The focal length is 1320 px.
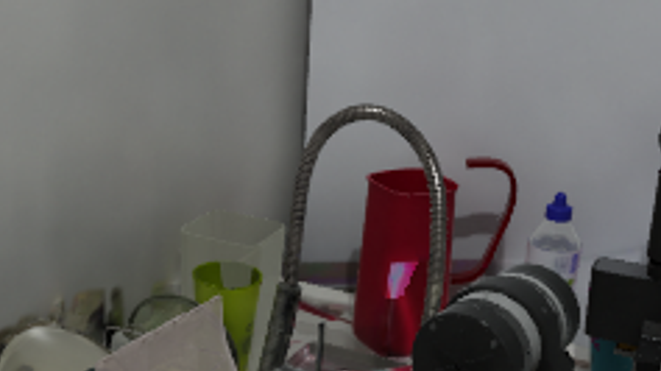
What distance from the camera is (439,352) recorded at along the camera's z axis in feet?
2.239

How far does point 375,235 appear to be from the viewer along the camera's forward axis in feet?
5.277

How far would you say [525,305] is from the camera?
697 mm

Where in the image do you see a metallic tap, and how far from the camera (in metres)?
(285, 319), 1.388 metres

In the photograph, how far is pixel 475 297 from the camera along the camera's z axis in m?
0.699

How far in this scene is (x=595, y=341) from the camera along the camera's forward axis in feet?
4.990

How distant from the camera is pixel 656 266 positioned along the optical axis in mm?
1337

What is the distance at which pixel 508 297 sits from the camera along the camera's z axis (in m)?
0.700
